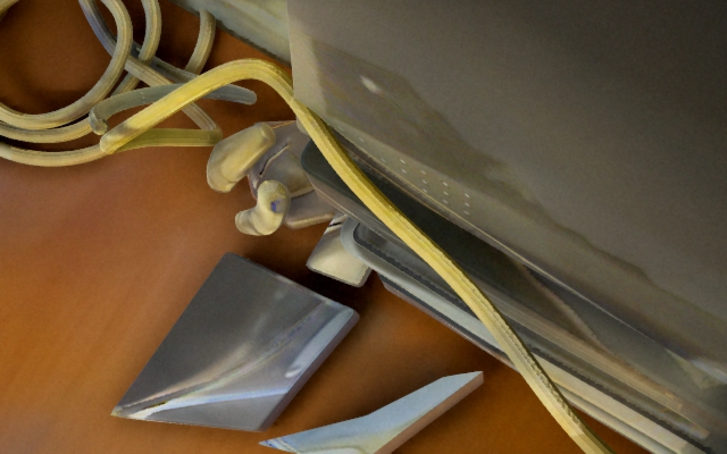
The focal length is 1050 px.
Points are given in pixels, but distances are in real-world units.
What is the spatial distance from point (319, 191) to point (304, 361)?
7.3 centimetres

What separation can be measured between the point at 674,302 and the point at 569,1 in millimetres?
120

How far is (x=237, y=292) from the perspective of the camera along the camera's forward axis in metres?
0.43

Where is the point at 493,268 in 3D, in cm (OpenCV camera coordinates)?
(4.4, 1.4, 35.4)

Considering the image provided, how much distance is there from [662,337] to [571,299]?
32mm

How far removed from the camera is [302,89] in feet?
1.10

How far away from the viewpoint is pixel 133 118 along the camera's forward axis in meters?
0.36

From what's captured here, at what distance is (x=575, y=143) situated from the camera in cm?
26.9

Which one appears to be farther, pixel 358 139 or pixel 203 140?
pixel 203 140

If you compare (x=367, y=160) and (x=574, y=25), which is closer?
(x=574, y=25)

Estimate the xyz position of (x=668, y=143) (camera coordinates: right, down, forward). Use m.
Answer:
(0.071, -0.020, 0.246)

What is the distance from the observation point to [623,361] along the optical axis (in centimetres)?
34.3

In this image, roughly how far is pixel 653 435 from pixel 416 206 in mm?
119

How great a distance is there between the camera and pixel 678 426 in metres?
0.38

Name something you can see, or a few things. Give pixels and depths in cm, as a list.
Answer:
- grey slab (264,345): 42.1 cm
- grey scrap (424,406): 37.7 cm
- coiled cable (211,134): 42.8 cm

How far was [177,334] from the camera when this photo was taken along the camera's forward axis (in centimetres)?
42.5

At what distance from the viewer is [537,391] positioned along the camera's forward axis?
12.87 inches

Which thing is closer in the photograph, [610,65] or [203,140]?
[610,65]
